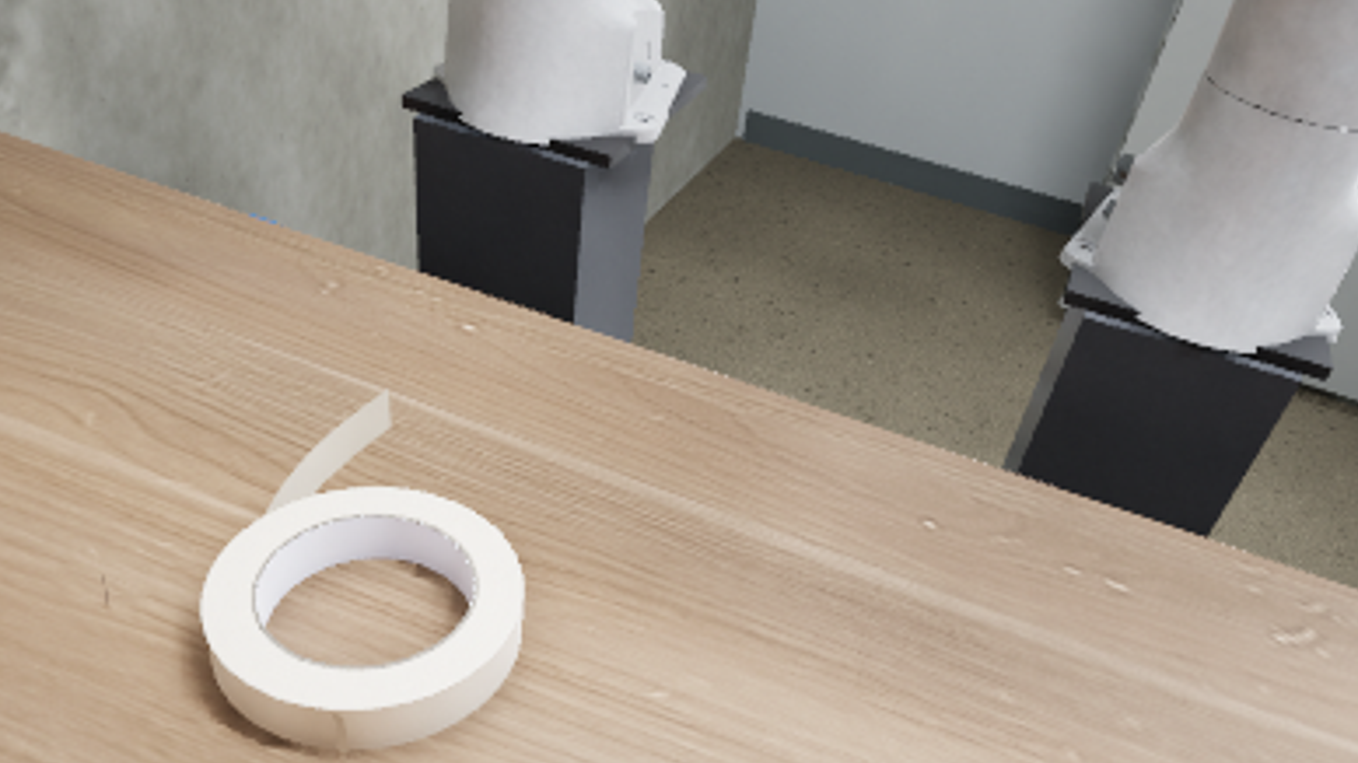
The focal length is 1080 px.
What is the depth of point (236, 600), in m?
0.396
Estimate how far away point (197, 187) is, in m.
1.236
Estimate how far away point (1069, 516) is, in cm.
54.3
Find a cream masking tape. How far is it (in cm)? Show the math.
Pixel: (379, 701)
Edge pixels: (203, 617), (521, 617)
Span in pixels = 521 - 203 = 318 px
Real span ≈ 11.3 cm
Depth = focal length × real span / span in pixels = 1080 × 11.3 / 318 = 38.4 cm
